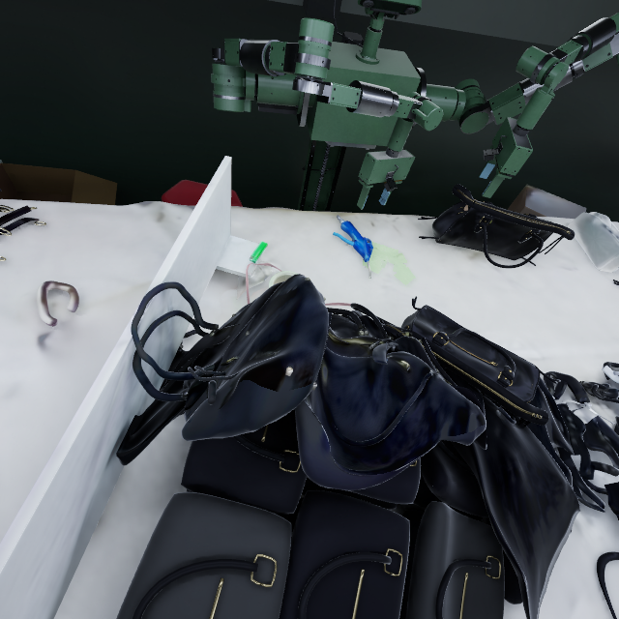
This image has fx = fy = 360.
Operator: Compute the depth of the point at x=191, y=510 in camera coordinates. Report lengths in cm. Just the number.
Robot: 50.6
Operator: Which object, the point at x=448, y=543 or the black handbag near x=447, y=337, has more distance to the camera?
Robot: black handbag near x=447, y=337
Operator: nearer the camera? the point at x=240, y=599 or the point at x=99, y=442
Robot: point at x=240, y=599
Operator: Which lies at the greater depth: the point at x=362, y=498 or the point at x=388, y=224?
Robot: point at x=388, y=224
